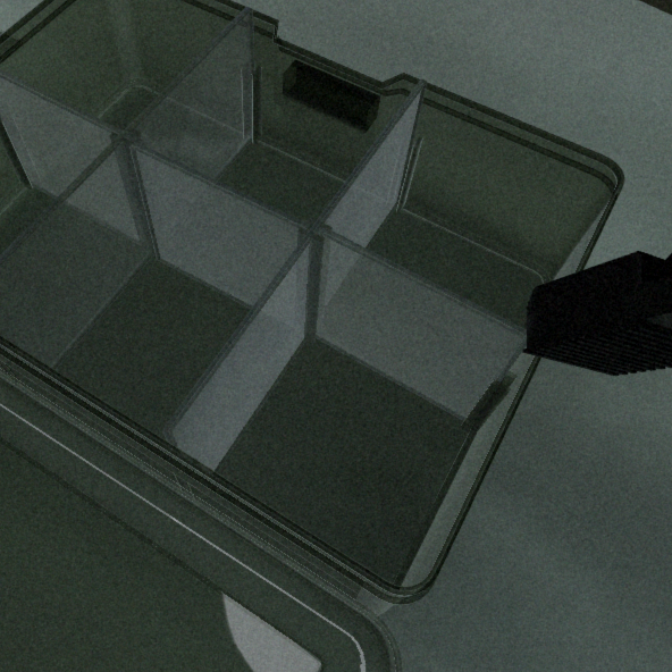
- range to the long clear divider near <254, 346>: 15.5cm
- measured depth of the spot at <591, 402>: 19.5cm
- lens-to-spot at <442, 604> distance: 16.8cm
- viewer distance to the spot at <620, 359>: 9.5cm
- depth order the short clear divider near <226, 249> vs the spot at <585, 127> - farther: the spot at <585, 127>
